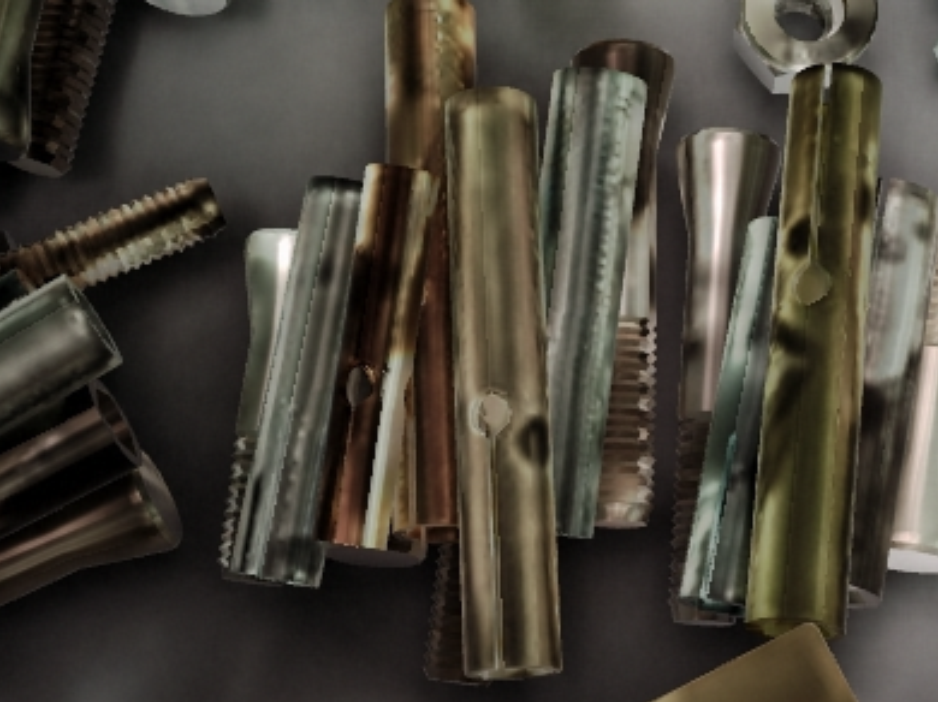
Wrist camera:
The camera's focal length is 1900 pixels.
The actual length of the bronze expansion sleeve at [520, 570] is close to 60mm.
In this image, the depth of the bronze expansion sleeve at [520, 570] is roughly 183mm.
